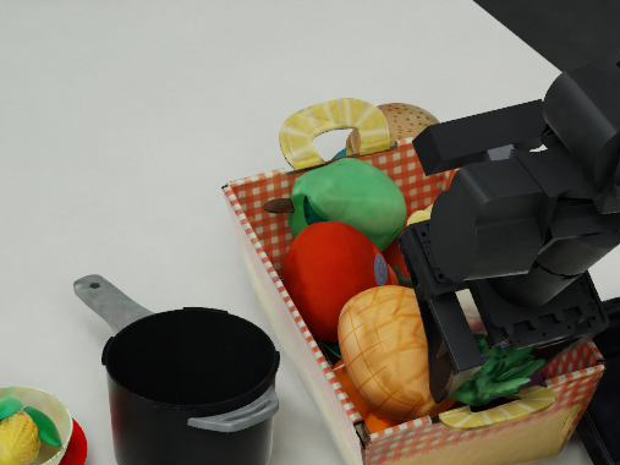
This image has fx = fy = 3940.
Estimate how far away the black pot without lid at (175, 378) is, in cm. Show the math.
Actual size ≈ 11.7 cm
Edge pixels: (108, 395), (279, 353)
Size in the image = √((279 − 108)² + (395 − 353)²) = 176 px
Distance = focal length × actual size ÷ size in the image = 3940 × 11.7 ÷ 176 = 261.9 cm
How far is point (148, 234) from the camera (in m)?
2.84
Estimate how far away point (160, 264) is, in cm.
281.5
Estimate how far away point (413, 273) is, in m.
2.55
